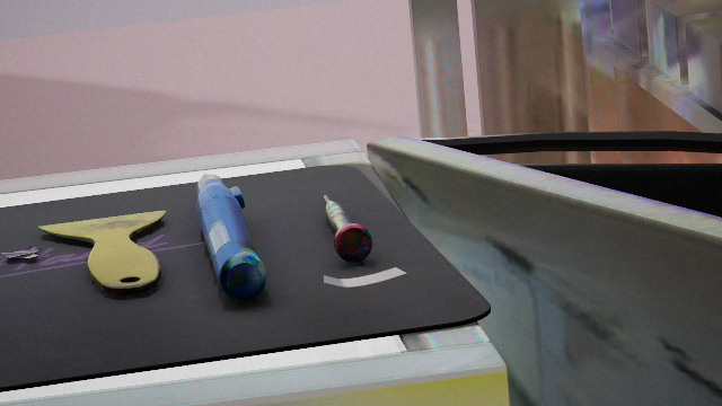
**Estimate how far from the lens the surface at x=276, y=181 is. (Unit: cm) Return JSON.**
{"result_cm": 128.7}

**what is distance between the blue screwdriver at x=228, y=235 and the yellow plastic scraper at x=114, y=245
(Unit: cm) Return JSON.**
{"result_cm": 8.4}

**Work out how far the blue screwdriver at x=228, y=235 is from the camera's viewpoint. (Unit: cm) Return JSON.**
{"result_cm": 111.1}

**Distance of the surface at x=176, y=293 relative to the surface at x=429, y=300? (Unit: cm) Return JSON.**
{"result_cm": 11.1}

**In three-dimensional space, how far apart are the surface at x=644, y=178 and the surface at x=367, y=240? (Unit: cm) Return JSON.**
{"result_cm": 127.8}

